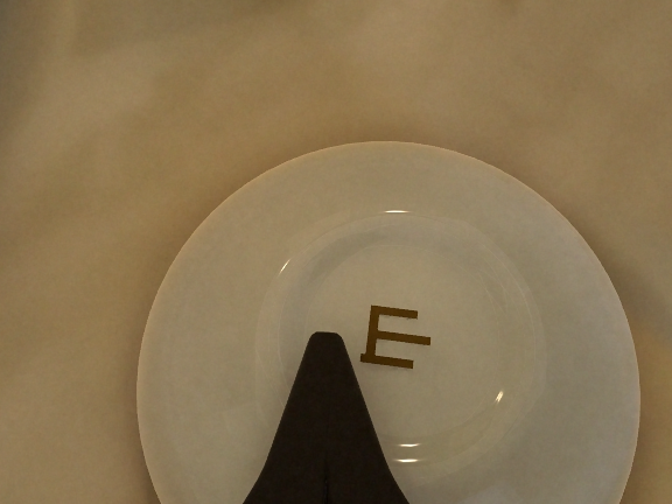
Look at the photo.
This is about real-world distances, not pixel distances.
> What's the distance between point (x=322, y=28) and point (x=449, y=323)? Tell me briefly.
11.2 centimeters or so.
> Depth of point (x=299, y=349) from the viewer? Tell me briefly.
Maybe 12.5 centimeters.
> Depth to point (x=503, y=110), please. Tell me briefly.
I'd estimate 19.3 centimeters.
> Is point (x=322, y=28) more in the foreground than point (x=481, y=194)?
no
